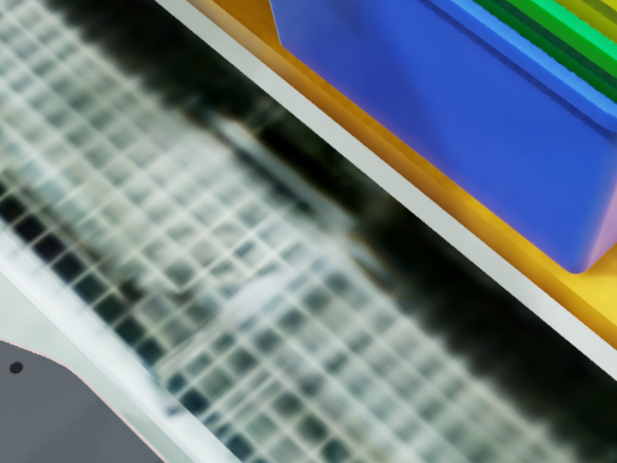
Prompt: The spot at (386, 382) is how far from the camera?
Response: Roughly 1476 mm.

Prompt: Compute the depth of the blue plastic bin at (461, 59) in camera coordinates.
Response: Roughly 573 mm.

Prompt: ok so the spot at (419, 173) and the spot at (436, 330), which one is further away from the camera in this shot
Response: The spot at (436, 330).

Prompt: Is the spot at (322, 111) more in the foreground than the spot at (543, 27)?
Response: Nope.

